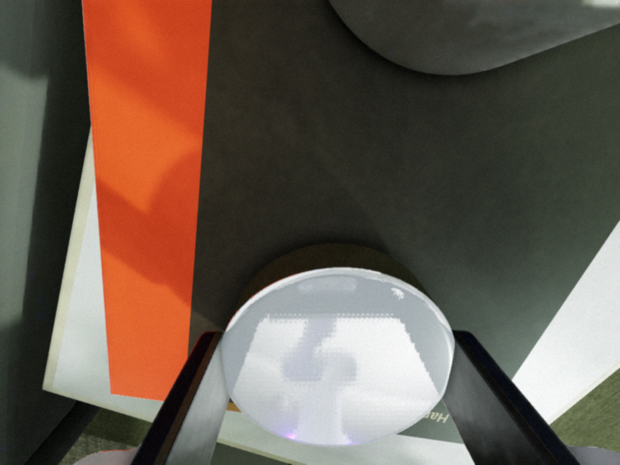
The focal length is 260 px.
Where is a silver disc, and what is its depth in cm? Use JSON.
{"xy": [350, 383], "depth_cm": 6.9}
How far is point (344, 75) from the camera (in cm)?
6.5
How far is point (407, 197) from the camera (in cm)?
7.6
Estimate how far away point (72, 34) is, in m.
0.224
